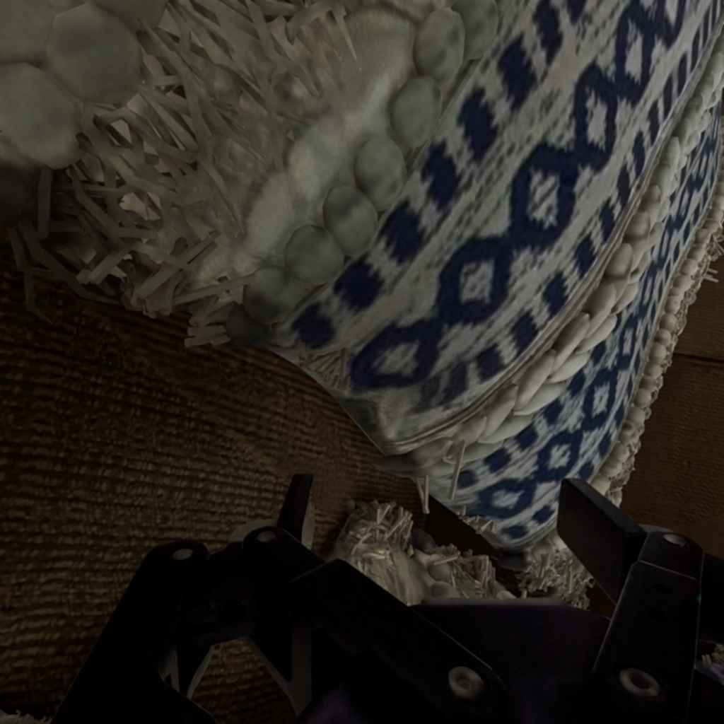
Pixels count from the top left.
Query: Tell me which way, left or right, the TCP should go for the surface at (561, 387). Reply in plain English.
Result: The surface at (561, 387) lies to the gripper's right.
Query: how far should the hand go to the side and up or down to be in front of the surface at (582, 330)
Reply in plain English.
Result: In the plane at right angles to the fingers, the tool must move to align with the surface at (582, 330) by 73 millimeters right and 54 millimeters up.
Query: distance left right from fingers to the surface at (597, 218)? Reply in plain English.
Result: The left-right offset of the surface at (597, 218) with respect to the end effector is 76 millimeters right.
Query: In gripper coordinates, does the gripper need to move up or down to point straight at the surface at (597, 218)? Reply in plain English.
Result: In gripper coordinates, pointing straight at the surface at (597, 218) requires the gripper to move up.
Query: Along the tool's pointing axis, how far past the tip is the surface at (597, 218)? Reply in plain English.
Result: Counting only the direction the gripper points, the surface at (597, 218) is ahead of the jaw tips by 38 millimeters.
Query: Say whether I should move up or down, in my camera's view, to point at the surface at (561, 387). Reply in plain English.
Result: From the wrist cam's viewpoint, getting the tool on the surface at (561, 387) means going up.
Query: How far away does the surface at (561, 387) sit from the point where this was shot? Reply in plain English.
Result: Seen from the camera, the surface at (561, 387) lies at a depth of 209 millimeters.
